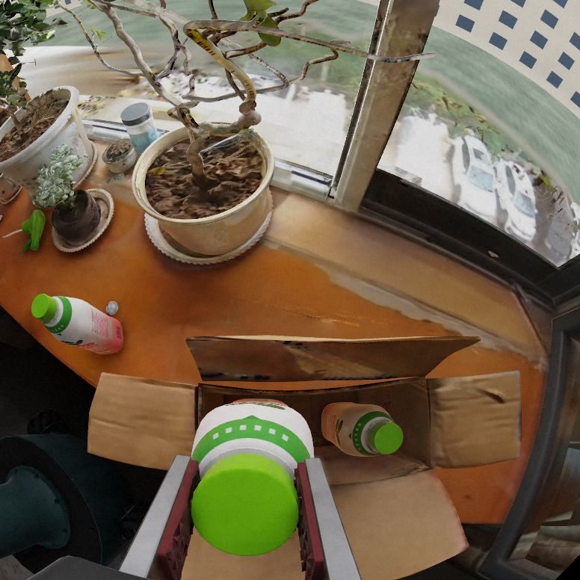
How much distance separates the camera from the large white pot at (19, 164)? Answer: The large white pot at (19, 164) sits about 33.1 cm away.
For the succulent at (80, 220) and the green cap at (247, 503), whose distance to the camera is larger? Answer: The succulent is further away.
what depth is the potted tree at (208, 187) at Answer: It's 39.0 cm away.
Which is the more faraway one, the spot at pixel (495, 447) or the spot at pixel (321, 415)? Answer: It's the spot at pixel (321, 415).
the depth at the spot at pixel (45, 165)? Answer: Roughly 37.5 cm.
